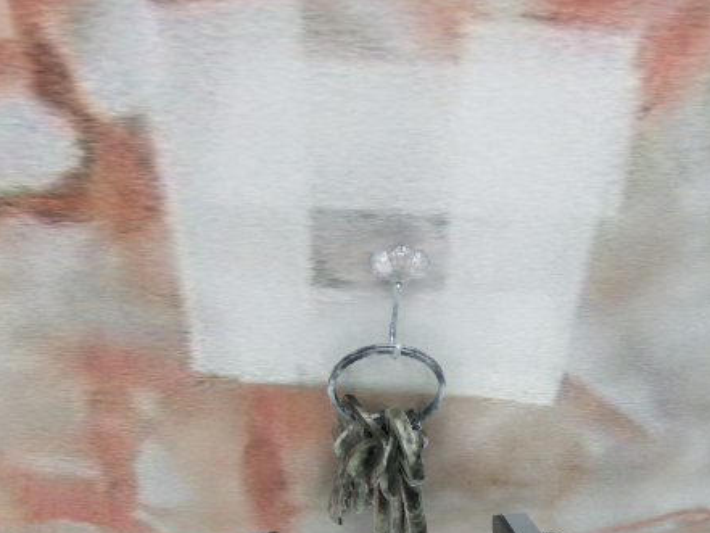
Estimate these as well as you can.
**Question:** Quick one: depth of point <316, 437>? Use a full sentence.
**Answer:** The camera is separated from point <316, 437> by 8.0 in.

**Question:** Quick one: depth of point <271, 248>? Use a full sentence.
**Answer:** The camera is separated from point <271, 248> by 6.4 in.

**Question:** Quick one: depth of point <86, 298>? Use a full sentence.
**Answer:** The camera is separated from point <86, 298> by 6.8 in.

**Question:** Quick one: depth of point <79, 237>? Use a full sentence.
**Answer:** The camera is separated from point <79, 237> by 6.3 in.

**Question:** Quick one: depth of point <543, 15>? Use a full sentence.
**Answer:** The camera is separated from point <543, 15> by 5.1 in.

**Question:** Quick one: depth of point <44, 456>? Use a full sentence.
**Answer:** The camera is separated from point <44, 456> by 8.3 in.

